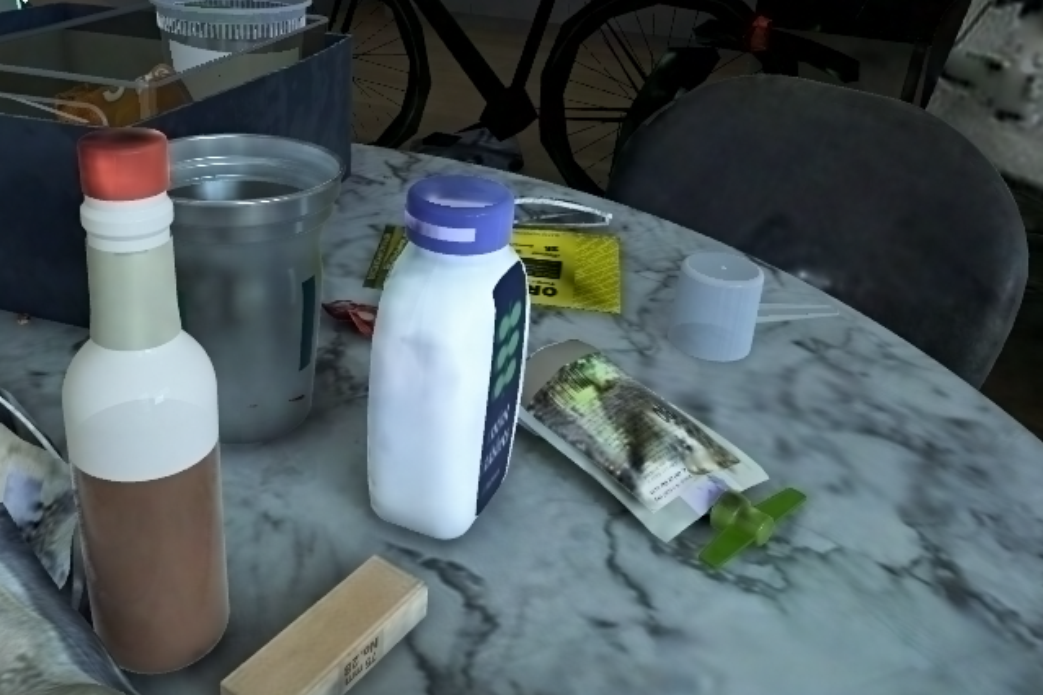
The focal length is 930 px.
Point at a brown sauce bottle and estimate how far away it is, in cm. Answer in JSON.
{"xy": [152, 579], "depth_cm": 28.8}
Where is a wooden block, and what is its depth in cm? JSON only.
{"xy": [263, 690], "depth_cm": 28.5}
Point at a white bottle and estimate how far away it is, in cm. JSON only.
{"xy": [439, 464], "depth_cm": 34.7}
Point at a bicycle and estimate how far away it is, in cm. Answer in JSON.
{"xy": [761, 30], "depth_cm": 230.7}
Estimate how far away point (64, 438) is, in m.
0.425
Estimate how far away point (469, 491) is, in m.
0.362
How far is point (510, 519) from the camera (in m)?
0.388
